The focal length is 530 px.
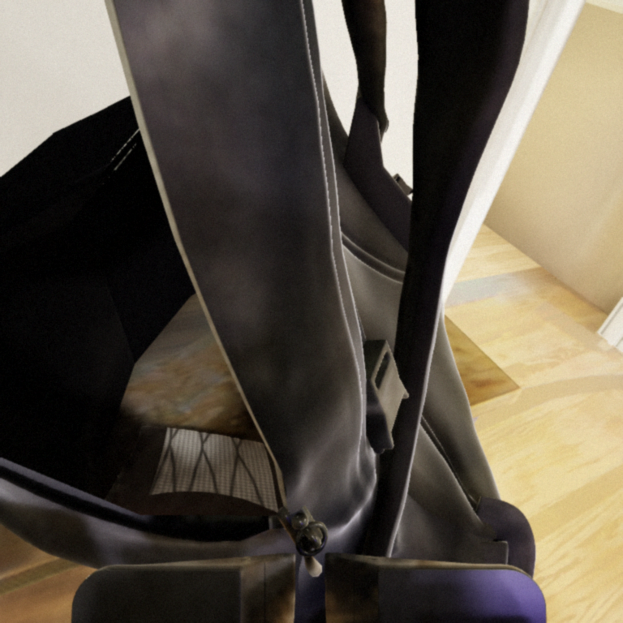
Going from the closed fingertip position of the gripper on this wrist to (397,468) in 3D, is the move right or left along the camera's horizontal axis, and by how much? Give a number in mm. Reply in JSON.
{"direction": "right", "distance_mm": 35}

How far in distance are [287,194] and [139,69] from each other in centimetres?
3.2

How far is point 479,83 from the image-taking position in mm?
164

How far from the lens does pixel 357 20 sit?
31.2 cm

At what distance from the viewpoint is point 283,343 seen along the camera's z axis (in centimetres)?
11.2

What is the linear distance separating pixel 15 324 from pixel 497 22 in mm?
223

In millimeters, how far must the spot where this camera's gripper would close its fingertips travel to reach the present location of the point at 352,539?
68

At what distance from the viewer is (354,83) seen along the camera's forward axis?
2.070 ft

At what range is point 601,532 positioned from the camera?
1.311m

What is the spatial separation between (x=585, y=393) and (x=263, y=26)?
191.8cm

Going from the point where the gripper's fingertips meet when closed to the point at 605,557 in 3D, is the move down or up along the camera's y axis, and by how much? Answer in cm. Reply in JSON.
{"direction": "down", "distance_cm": 50.9}

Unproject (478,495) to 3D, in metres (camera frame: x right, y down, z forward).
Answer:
(0.103, 0.114, 0.327)

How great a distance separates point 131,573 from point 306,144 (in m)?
0.082

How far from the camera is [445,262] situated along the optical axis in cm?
19.9

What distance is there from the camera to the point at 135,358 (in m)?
0.385

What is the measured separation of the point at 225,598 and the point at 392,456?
0.139m

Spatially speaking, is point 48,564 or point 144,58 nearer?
point 144,58

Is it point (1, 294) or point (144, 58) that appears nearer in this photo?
point (144, 58)

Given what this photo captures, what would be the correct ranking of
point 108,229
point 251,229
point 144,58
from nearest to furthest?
point 144,58, point 251,229, point 108,229

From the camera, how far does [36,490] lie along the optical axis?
15.1 centimetres

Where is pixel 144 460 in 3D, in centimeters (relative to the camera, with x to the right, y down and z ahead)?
(-8.2, 7.3, 25.8)

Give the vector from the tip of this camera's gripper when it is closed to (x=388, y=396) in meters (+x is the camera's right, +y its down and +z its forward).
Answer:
(0.025, -0.048, 0.017)

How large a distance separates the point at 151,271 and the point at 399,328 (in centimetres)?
22.5

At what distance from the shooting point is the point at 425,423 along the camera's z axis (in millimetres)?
331

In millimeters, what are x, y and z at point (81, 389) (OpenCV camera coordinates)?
(-129, 44, 296)

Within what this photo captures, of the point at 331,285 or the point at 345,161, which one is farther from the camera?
the point at 345,161

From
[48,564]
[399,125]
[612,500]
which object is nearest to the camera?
[48,564]
